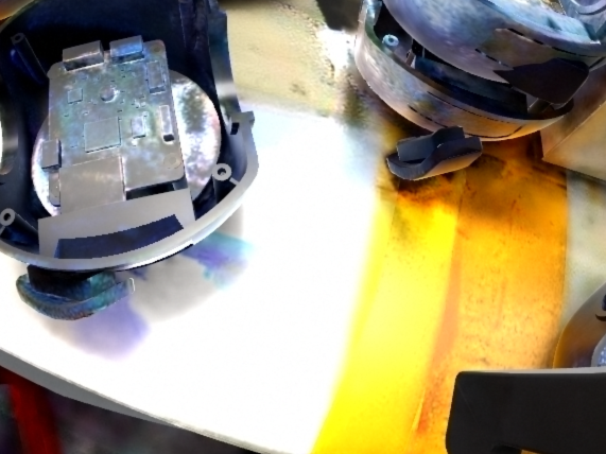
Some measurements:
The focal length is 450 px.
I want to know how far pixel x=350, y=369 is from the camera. Approx. 13.6cm
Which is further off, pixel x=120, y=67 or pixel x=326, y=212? Pixel x=326, y=212
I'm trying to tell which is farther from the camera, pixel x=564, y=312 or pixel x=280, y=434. Pixel x=564, y=312
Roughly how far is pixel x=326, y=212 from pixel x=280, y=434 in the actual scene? Approx. 7.4cm
